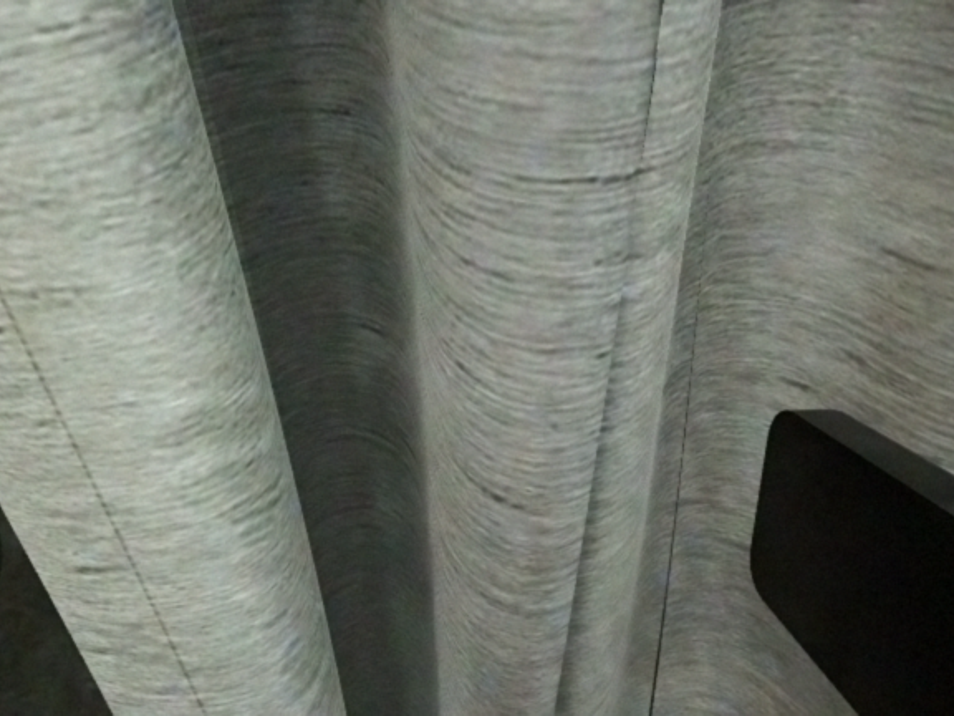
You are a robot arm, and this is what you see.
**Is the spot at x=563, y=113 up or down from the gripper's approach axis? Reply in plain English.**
To aim directly at the spot at x=563, y=113, the end effector must shift, in its own frame, up.

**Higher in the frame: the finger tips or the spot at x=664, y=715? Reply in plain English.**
The finger tips are higher in the frame.

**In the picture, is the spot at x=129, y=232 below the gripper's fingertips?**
No.

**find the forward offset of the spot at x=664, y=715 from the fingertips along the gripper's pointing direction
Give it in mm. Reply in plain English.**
The spot at x=664, y=715 lies ahead of the gripper tips, along the gripper axis, by 255 mm.

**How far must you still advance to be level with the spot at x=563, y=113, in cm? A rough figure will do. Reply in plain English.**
The remaining forward travel before the fingers are even with the spot at x=563, y=113 is 7 cm.

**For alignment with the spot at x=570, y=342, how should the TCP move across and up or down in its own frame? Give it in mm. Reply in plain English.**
The alignment correction needed for the spot at x=570, y=342 in the end effector's frame is 46 mm to the right and 11 mm down.

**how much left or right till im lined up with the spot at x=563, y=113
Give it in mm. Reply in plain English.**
The arm's lateral step to align the jaws with the spot at x=563, y=113 is 37 mm to the right.

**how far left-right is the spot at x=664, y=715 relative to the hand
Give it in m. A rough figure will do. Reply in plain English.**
The TCP must translate sideways to align with the spot at x=664, y=715, by 0.15 m to the right.

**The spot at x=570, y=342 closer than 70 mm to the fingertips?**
No

